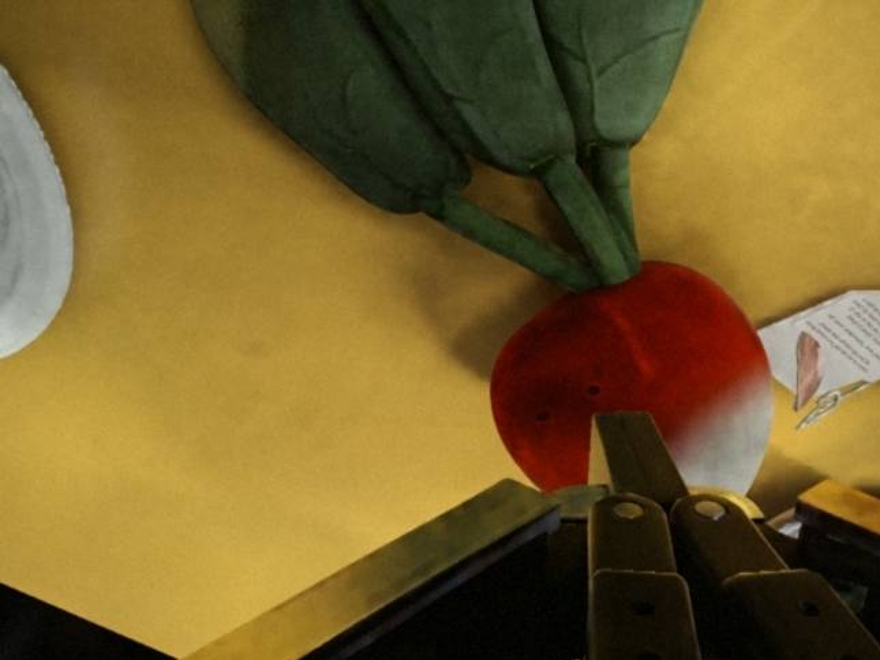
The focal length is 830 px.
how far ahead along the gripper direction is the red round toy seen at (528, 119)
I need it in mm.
Around 51 millimetres.
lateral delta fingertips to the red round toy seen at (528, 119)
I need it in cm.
Left 1.6 centimetres.
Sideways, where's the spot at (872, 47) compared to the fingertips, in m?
Right 0.065 metres.
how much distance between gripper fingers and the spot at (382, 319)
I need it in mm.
Around 125 millimetres.
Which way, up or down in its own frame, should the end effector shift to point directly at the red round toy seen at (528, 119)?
Up.
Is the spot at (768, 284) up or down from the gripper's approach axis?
Up.
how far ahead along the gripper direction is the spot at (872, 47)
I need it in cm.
Around 5.5 centimetres.
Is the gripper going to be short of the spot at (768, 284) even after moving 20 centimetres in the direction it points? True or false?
False.
